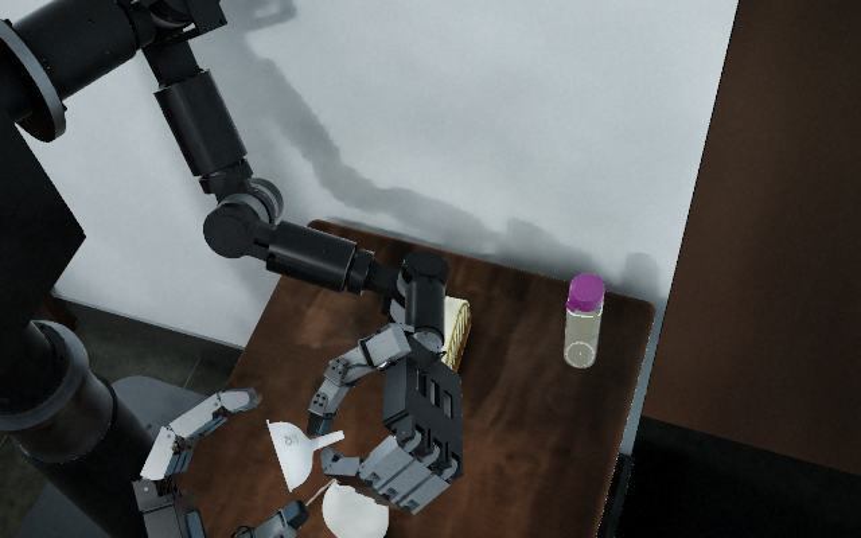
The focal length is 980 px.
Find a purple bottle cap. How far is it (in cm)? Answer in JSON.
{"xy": [583, 288], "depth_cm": 136.2}
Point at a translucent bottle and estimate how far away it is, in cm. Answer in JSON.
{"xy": [577, 327], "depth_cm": 141.5}
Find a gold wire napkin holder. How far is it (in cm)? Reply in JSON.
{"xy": [463, 339], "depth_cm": 155.3}
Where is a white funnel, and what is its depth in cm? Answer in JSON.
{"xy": [287, 433], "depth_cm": 109.6}
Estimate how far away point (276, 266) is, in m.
1.30
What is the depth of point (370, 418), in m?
1.50
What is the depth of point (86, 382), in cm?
134.9
